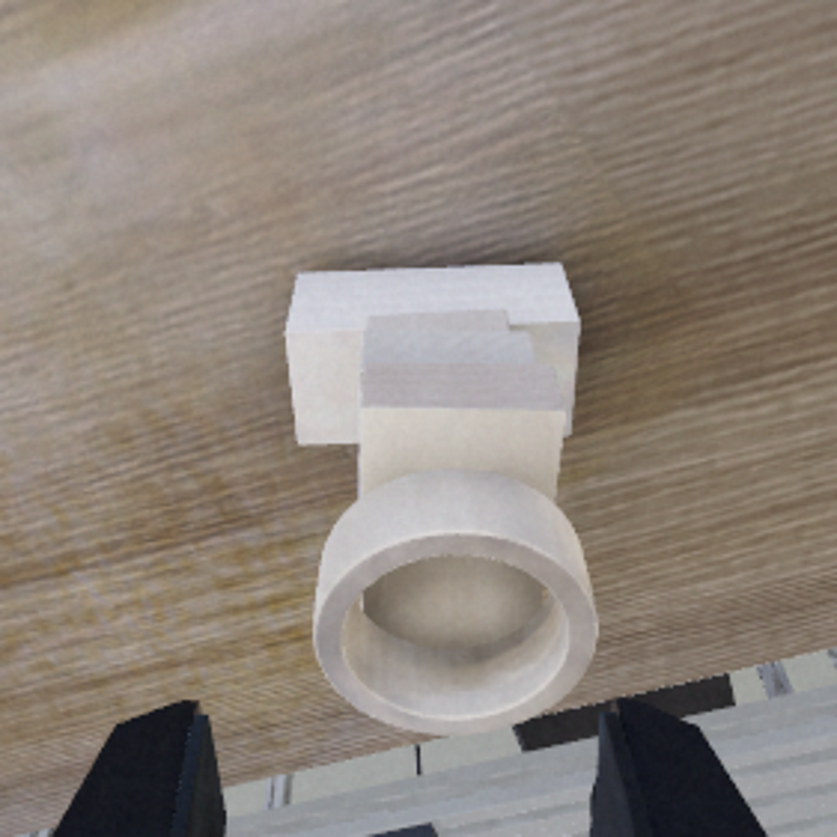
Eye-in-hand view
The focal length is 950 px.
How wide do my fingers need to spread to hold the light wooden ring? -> about 4.0 centimetres
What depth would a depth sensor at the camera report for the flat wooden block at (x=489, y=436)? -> about 13.9 centimetres
